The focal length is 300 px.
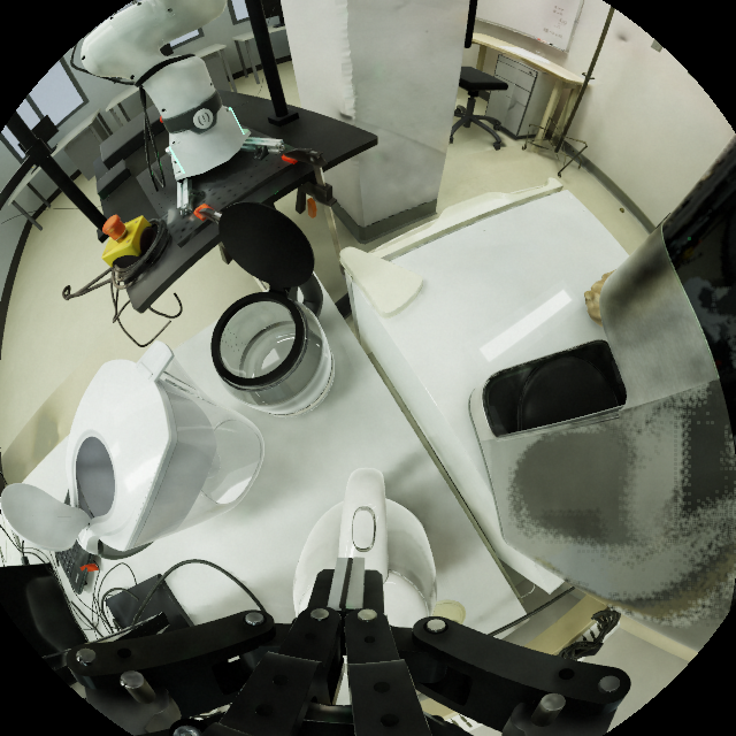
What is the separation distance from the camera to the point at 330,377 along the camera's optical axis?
1.418 feet

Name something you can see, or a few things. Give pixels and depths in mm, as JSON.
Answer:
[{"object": "long cream panel", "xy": [441, 227], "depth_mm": 394}, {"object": "water filter pitcher", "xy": [219, 457], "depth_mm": 280}, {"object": "yellow emergency stop box", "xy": [135, 245], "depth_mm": 396}, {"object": "glass coffee pot", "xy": [269, 374], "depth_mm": 313}]

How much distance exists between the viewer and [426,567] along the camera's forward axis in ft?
0.714

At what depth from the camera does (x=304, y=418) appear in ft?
1.487

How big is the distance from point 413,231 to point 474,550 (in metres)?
0.496

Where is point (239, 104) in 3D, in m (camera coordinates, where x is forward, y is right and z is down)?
(0.646, -0.417, -0.857)

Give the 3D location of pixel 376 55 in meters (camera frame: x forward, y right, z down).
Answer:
(0.562, 0.026, -0.954)

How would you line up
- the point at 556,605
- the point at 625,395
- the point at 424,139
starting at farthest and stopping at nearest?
the point at 424,139
the point at 556,605
the point at 625,395

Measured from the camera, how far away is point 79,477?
8.12 inches

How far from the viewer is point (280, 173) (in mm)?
480

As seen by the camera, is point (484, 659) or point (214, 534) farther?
point (214, 534)

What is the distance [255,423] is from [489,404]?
35.1cm

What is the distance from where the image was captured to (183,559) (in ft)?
1.258

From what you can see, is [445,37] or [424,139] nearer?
[445,37]

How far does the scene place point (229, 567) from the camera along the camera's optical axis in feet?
1.253

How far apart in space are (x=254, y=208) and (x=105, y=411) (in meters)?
0.230

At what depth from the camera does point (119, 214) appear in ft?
1.688

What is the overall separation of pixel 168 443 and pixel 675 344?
296 millimetres
